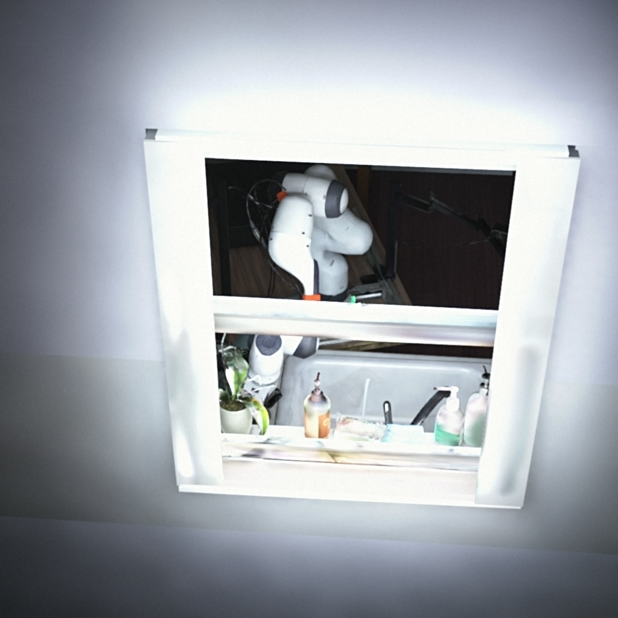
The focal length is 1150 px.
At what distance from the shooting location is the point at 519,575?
2.80 meters

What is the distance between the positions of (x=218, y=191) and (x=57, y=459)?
1.10 m

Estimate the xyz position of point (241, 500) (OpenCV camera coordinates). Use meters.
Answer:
(-0.160, 0.454, 2.720)

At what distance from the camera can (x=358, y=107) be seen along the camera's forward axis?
6.769 ft

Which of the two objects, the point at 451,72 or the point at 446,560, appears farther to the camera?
the point at 446,560

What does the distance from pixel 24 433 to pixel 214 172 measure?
71.06 inches

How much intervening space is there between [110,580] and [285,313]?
99.2 cm

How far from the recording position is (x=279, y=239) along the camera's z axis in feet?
9.73

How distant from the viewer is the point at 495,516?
8.801 ft

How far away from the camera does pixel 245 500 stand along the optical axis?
8.922 ft

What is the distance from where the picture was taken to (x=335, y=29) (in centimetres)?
197.6

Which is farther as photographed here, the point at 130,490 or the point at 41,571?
the point at 41,571

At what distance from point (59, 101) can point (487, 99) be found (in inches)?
30.70

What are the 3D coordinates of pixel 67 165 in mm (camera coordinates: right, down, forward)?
(-462, -274, 2190)

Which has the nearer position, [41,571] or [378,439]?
[378,439]

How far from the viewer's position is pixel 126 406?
2.56 metres

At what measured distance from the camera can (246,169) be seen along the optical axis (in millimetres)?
4253
